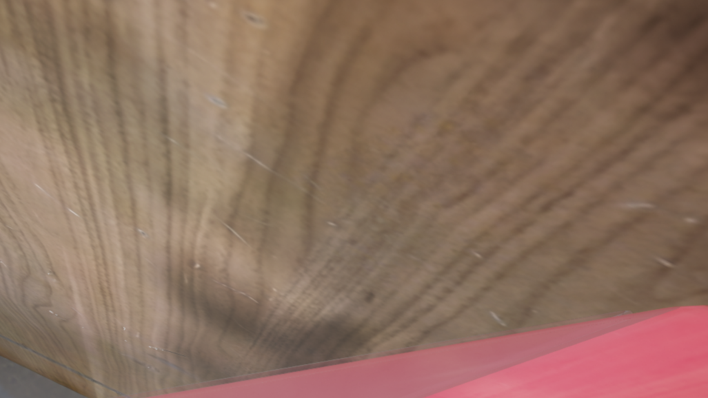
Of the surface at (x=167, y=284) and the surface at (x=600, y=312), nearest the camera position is the surface at (x=600, y=312).
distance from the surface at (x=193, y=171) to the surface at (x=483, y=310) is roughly 3.6 inches
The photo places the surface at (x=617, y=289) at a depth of 9.0 inches.
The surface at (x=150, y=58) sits 8.9 inches from the camera.
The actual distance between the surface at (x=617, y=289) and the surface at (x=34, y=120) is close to 7.1 inches.
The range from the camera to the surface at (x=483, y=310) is 11.1 inches.
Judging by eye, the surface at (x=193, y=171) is 11.1 inches from the camera.
